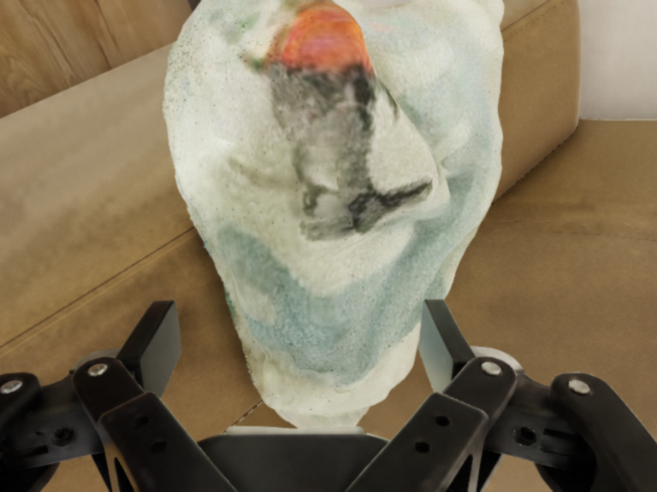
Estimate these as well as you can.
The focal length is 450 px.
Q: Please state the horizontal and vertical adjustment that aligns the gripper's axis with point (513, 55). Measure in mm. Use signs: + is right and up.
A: (119, 93)
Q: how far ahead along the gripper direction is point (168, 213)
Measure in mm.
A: 32
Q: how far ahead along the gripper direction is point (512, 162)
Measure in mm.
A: 134
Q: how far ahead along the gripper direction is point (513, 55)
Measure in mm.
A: 125
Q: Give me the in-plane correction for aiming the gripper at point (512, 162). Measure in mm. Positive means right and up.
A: (132, 30)
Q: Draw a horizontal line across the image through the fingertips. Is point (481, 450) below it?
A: yes
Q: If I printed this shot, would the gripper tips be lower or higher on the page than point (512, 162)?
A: lower
